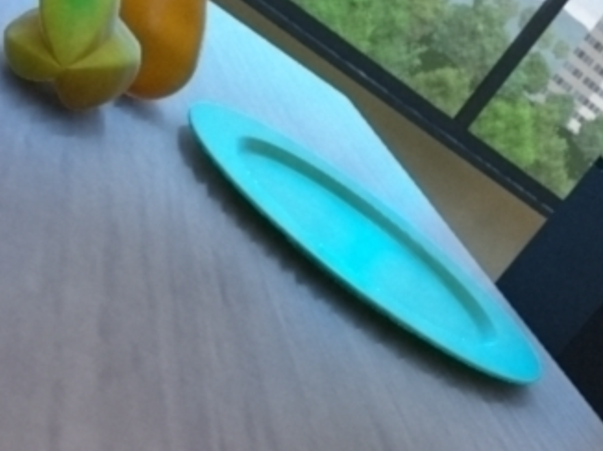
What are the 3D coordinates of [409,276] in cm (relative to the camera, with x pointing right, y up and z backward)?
(6.4, -3.0, -60.9)

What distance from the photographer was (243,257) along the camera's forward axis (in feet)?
1.473

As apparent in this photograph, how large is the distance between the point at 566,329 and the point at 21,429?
0.676 meters

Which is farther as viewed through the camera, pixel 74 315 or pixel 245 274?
pixel 245 274

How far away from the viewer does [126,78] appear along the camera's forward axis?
1.501ft

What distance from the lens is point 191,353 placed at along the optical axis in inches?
12.92

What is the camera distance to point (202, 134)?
0.529m

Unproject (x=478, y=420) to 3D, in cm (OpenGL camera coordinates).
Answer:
(8.1, -8.9, -46.9)

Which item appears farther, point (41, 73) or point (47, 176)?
point (41, 73)

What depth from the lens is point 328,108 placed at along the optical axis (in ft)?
3.515

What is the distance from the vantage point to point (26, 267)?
30.6cm

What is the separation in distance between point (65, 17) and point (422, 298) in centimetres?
25.9

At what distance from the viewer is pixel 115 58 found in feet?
1.454

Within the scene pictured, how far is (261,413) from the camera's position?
0.324 meters

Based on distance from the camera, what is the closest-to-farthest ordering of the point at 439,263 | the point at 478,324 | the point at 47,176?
the point at 47,176 < the point at 478,324 < the point at 439,263

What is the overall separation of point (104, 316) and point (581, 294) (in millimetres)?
618

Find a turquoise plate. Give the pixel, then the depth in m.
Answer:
[367, 268], 0.556 m

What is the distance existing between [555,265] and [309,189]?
35.1 cm

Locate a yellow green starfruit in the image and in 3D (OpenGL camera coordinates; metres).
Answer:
[74,12], at (-0.093, 0.088, -0.430)
